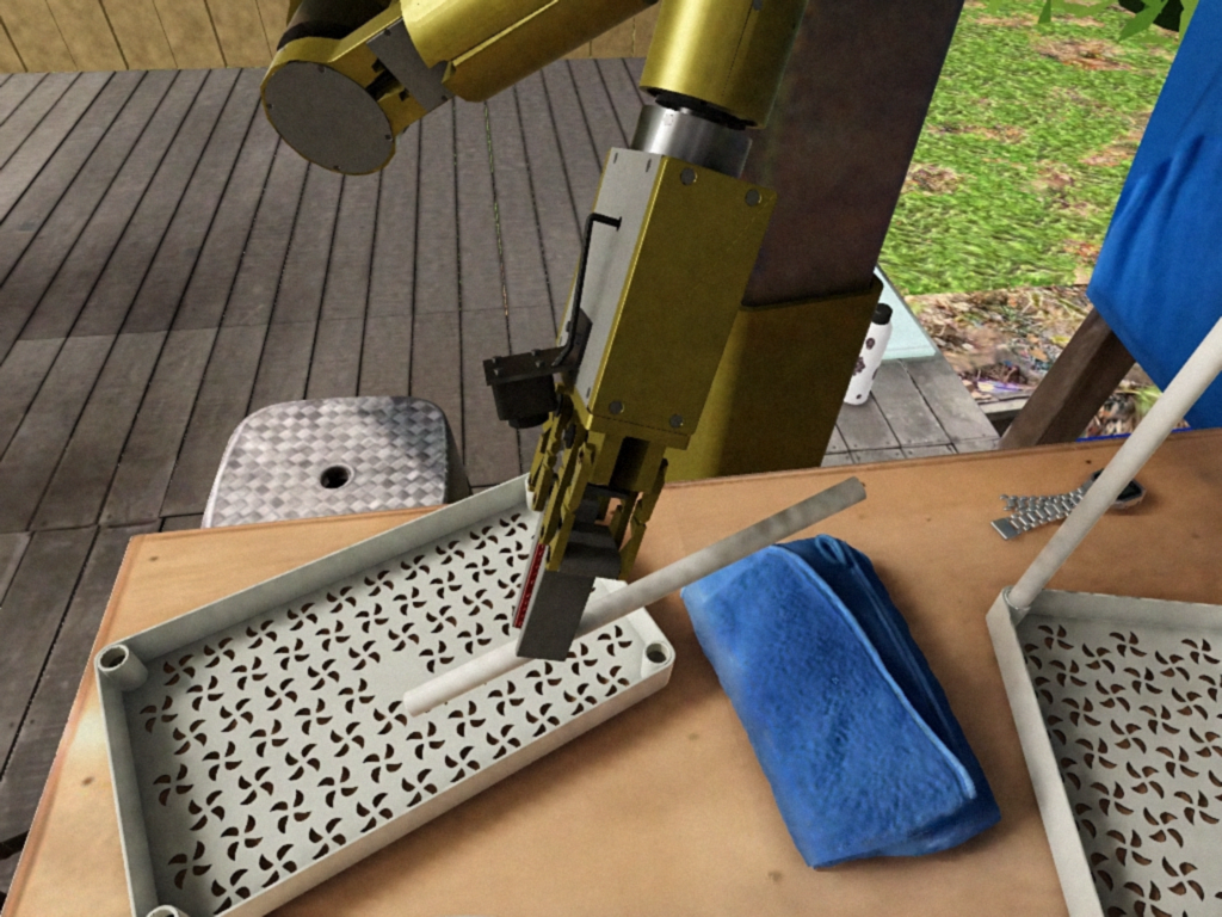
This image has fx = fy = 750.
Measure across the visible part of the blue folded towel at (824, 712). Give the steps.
Actual size ≈ 11.2 cm
Edge pixels: (753, 747), (928, 664)
Size in pixels = √((928 - 753)² + (747 - 664)²) = 194 px
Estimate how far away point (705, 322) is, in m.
0.255
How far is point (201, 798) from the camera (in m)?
0.386
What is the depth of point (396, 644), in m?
0.449
